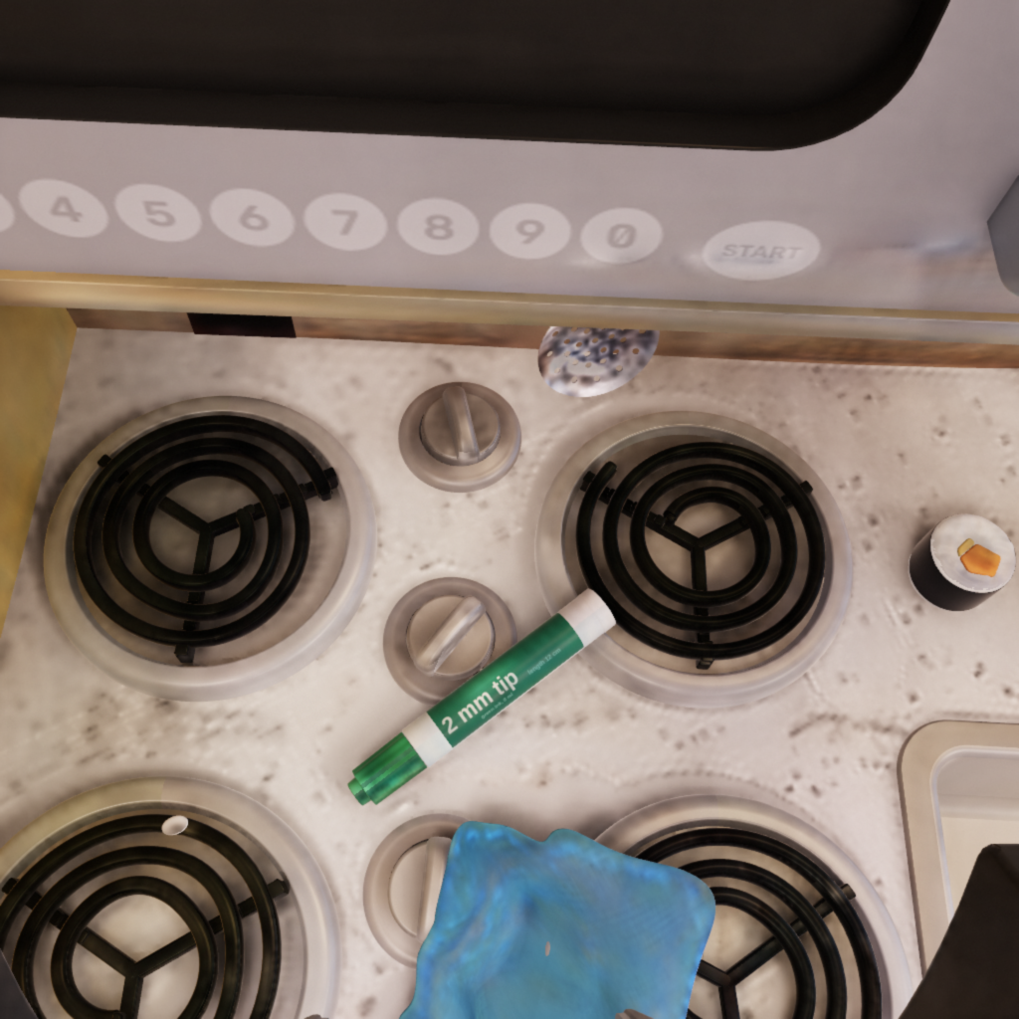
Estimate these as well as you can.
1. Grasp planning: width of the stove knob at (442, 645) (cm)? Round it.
3cm.
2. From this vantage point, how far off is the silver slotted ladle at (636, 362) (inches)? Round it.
16in.
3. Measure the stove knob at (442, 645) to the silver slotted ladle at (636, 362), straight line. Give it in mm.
136mm.
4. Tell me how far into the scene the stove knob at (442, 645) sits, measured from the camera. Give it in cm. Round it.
40cm.
